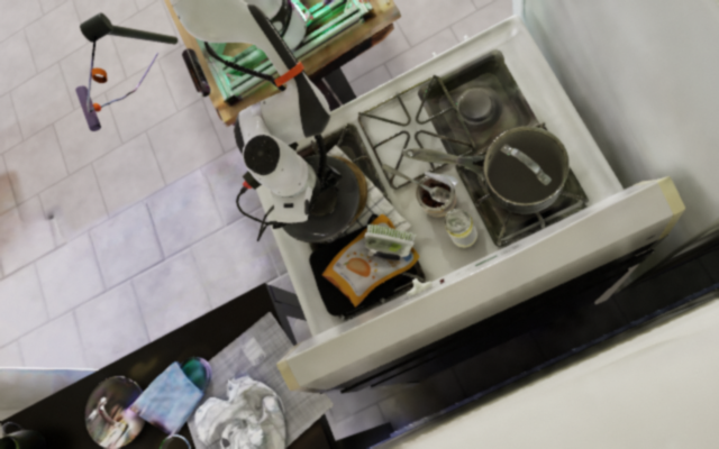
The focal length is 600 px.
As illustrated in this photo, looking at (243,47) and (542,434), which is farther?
(243,47)

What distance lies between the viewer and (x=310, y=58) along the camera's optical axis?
1765 mm

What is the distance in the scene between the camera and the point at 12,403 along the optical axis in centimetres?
196.7

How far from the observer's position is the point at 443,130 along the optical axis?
143.1cm

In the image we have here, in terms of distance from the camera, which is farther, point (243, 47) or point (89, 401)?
point (243, 47)

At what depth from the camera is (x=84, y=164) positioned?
9.204 ft

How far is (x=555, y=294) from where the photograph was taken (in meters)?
1.30

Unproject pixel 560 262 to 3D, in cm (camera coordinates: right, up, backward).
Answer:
(34.6, -6.5, -103.6)

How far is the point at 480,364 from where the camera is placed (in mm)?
2149

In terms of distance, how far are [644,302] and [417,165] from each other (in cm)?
112.7

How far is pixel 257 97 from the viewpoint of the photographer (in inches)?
70.29

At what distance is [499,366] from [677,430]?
2.06 m

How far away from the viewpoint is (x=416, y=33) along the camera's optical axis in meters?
2.51

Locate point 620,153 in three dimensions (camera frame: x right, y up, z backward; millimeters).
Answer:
(561, 153, -1292)

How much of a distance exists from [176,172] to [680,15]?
7.348 ft

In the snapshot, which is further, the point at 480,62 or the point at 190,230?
the point at 190,230

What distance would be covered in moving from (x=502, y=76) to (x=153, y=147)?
1819mm
